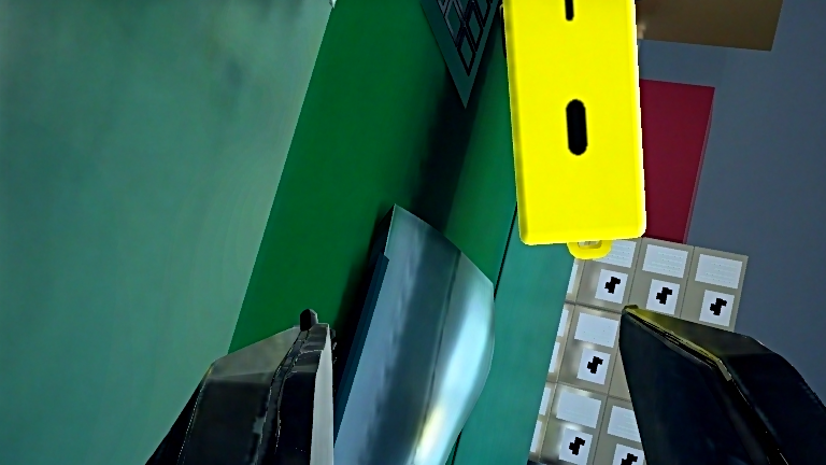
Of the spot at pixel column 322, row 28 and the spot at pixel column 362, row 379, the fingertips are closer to the spot at pixel column 322, row 28.
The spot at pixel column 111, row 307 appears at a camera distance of 260 millimeters.
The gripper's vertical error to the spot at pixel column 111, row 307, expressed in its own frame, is 79 millimeters down.
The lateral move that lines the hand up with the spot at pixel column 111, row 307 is 103 millimeters to the left.
